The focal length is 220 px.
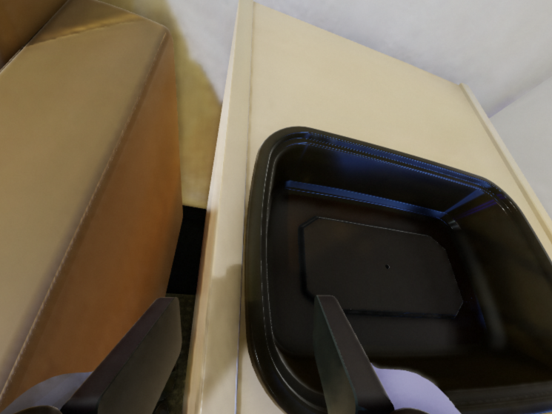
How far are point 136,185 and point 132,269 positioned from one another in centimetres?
11.6

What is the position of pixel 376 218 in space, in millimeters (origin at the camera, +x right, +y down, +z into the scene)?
(82, 11, 186)

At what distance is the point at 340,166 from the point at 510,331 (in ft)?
0.571

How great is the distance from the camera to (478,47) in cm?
34.4

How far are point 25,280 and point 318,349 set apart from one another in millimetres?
170

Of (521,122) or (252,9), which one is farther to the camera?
(521,122)

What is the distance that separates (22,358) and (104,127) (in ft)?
0.546

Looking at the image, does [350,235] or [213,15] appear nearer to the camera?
[350,235]

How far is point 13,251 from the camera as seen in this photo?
0.125 m

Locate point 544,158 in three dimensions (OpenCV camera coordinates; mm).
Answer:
(421, -75, 371)

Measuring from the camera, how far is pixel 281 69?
238mm

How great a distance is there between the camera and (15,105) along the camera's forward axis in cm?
16.5

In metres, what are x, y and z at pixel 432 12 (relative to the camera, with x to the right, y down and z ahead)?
(0.202, -0.252, 0.307)

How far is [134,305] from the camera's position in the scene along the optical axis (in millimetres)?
313

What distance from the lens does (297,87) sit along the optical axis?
9.19 inches

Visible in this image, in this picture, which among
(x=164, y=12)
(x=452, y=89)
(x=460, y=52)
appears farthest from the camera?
(x=452, y=89)

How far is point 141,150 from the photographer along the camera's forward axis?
0.237m

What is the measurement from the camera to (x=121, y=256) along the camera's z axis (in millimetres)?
228

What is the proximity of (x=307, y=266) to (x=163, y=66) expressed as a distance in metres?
0.293

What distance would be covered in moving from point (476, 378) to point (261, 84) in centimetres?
26.0

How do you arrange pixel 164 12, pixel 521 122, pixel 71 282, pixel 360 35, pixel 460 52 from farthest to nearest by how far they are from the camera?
1. pixel 521 122
2. pixel 460 52
3. pixel 360 35
4. pixel 164 12
5. pixel 71 282

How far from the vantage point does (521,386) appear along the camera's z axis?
11.5 cm

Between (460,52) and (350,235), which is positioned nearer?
(350,235)
